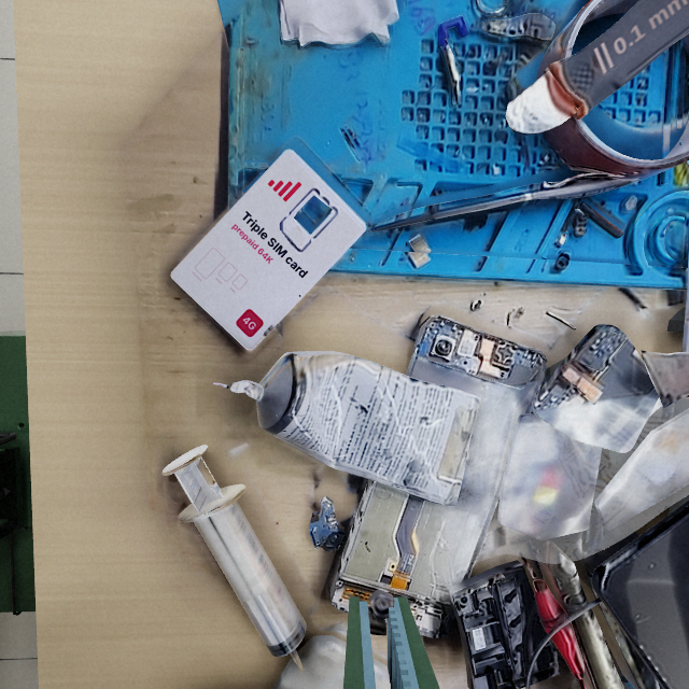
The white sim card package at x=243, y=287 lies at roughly 20.2 centimetres from the camera.
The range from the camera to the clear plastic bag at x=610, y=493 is 19.6 centimetres.
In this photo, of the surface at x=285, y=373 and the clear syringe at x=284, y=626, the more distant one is the clear syringe at x=284, y=626.
